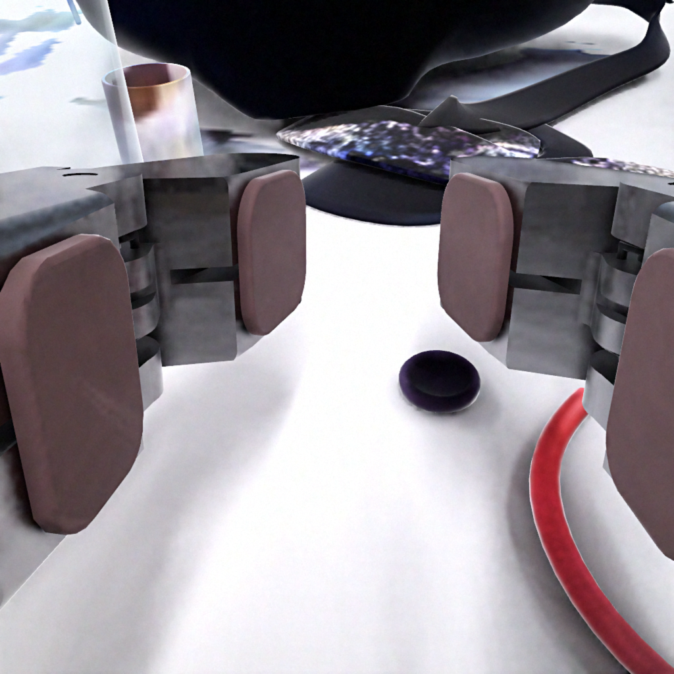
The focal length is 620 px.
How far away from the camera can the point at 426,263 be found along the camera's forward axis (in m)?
0.224

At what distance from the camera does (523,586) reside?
0.414 ft

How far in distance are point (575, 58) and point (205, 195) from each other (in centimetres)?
41.5

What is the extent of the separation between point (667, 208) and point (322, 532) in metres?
0.098

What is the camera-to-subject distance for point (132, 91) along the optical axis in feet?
0.837

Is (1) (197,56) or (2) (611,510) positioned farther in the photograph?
(1) (197,56)

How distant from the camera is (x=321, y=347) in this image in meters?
0.188

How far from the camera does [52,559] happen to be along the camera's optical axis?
133 mm

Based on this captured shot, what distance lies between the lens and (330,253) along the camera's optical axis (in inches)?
9.11

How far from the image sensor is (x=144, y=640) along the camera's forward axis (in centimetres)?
11.9

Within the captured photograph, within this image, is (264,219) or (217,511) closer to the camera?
(264,219)

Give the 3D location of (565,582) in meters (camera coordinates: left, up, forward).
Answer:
(-0.045, -0.048, 0.122)

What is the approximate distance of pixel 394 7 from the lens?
299 millimetres

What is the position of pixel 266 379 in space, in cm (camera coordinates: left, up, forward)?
(2.0, -1.2, 17.7)

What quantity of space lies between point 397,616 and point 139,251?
0.279 ft

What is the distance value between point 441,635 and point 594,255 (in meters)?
0.077

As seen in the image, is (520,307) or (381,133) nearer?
(520,307)
